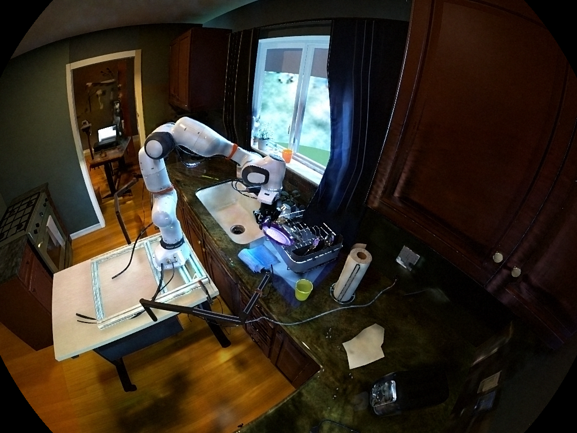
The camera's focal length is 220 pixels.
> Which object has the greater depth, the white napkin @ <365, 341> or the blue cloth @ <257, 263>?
The blue cloth is further away.
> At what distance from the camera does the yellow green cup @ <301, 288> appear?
The depth is 39.4 inches.
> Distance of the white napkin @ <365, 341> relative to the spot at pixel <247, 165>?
Best guess: 34.9 inches.
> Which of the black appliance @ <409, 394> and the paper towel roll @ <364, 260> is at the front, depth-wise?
The black appliance is closer to the camera.
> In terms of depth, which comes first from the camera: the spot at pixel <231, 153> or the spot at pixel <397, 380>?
Pretty sure it's the spot at pixel <397, 380>.
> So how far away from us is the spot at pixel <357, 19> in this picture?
About 27.5 inches from the camera.
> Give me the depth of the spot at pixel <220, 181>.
It's about 68.6 inches away.
